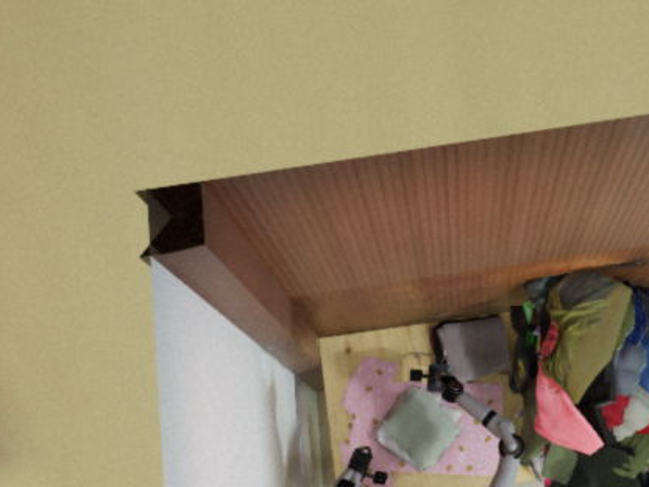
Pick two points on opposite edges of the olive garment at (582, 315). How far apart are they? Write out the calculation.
True size ≈ 41.1 cm
Edge pixels: (561, 387), (597, 270)
Size in the image = sqrt((597 - 561)^2 + (387 - 270)^2) = 122 px
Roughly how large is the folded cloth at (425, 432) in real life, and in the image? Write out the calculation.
True size ≈ 23.4 cm
Edge pixels: (399, 405), (444, 451)
Size in the image = sqrt((444 - 399)^2 + (451 - 405)^2) = 64 px
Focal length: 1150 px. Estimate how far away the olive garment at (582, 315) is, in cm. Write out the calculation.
Depth = focal length * true size / size in the image = 1150 * 41.1 / 122 = 387.4 cm
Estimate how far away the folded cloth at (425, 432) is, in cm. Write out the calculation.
Depth = focal length * true size / size in the image = 1150 * 23.4 / 64 = 420.5 cm
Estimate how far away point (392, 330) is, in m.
4.287
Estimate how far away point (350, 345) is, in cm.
429.2
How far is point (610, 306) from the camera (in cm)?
379.2
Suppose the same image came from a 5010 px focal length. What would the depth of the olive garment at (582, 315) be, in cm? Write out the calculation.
Depth = focal length * true size / size in the image = 5010 * 41.1 / 122 = 1687.8 cm
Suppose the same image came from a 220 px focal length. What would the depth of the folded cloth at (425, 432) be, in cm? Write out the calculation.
Depth = focal length * true size / size in the image = 220 * 23.4 / 64 = 80.4 cm
